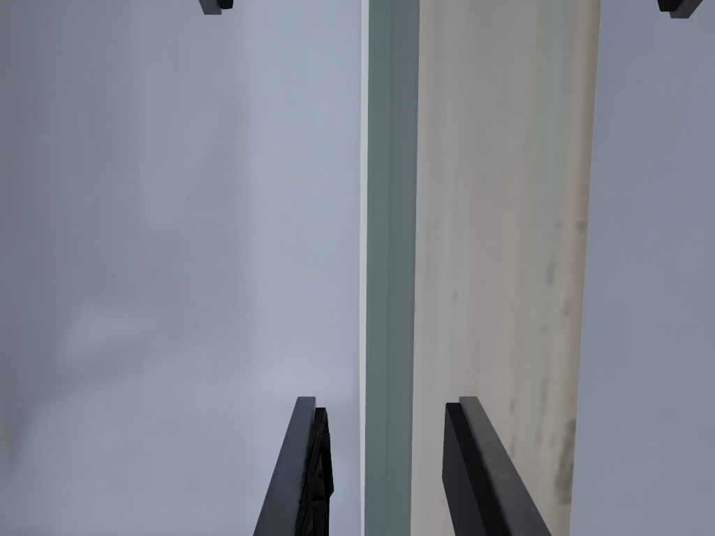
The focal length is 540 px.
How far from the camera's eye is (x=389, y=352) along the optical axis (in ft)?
0.33

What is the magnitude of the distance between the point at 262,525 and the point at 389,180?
0.195 feet

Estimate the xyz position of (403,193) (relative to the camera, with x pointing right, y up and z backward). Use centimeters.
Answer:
(0.9, 1.4, -10.1)

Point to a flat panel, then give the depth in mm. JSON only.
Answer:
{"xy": [374, 265], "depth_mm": 98}

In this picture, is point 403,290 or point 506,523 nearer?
point 506,523

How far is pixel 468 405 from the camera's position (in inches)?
4.31

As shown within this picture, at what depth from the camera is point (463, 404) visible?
0.361 ft

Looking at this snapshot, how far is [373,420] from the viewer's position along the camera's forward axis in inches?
3.97

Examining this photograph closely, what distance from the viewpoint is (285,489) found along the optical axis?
8.5 cm

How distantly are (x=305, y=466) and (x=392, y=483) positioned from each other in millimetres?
24

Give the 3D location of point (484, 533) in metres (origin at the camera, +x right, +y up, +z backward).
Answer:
(0.018, -0.039, -0.078)

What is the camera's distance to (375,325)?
0.325 feet

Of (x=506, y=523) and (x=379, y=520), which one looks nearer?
(x=506, y=523)

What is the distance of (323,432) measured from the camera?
0.333ft

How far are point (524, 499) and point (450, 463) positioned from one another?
0.082 feet

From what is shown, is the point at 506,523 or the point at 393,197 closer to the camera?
the point at 506,523

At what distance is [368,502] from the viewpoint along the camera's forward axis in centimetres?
10.3
